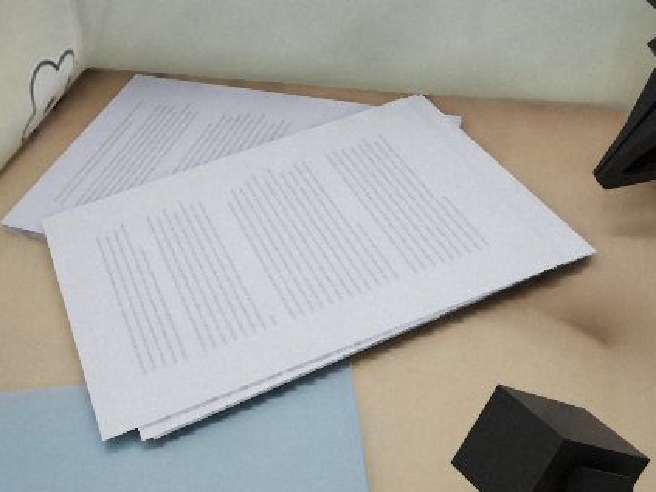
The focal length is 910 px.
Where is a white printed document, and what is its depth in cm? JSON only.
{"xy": [410, 228], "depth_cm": 60.8}
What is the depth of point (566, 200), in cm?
62.8
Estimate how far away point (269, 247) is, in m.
0.614
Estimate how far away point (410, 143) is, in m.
0.680
